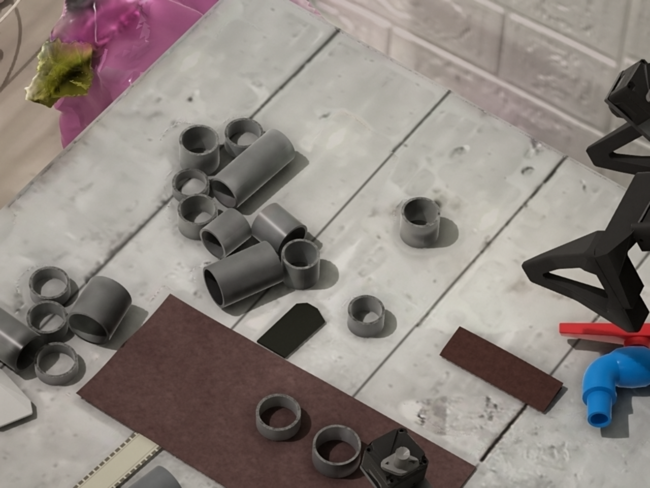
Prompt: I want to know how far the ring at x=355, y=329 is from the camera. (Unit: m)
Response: 1.62 m

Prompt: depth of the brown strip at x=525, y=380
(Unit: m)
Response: 1.61 m

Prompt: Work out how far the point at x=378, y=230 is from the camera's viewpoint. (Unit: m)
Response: 1.68 m

